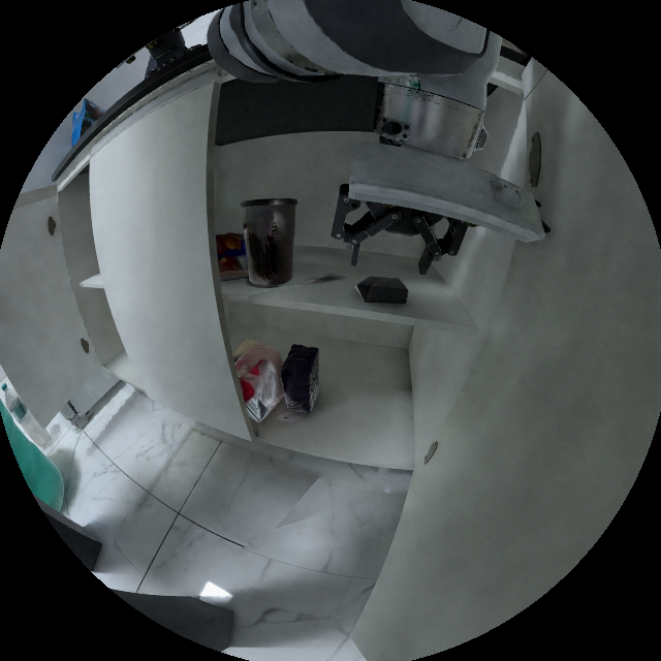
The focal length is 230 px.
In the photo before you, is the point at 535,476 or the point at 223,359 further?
the point at 223,359

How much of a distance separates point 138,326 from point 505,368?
23.36 inches

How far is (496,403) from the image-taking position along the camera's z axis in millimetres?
171

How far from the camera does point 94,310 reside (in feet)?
1.752

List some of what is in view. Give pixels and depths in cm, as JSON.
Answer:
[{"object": "dark packet", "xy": [303, 382], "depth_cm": 48.1}, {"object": "dark box", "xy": [387, 295], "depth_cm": 32.7}, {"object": "white cabinet door", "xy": [149, 259], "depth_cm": 28.4}]

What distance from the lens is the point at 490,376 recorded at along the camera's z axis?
0.206 meters

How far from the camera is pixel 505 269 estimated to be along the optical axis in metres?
0.217

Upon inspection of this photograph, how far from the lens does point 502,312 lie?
0.691ft

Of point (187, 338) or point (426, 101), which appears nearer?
point (426, 101)

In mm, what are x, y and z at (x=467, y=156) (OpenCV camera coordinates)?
(107, -136, 125)

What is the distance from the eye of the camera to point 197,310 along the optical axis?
12.20 inches

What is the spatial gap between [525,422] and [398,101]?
0.236 meters

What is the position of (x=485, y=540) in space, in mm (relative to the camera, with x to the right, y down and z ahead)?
(102, 138, 84)

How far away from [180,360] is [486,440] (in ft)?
1.587

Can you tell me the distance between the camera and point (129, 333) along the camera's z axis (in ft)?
1.289

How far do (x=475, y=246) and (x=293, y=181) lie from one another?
558 millimetres

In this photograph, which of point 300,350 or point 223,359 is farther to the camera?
point 300,350

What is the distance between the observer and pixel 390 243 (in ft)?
2.132
